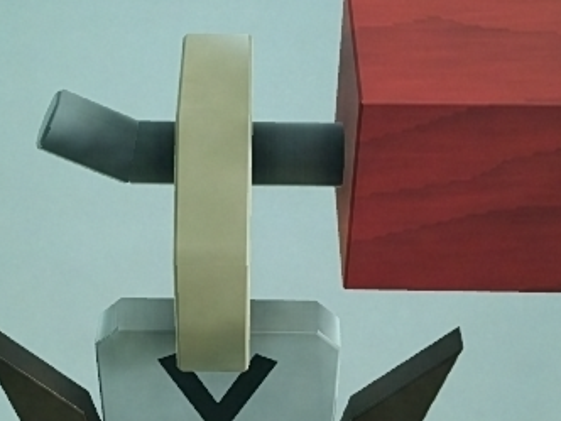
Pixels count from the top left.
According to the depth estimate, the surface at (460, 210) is 7.7 centimetres from the camera.
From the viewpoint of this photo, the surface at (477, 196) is 7.7 centimetres away.
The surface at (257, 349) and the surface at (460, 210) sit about 2.4 centimetres from each other.
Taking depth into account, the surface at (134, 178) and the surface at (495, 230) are 2.5 centimetres apart.
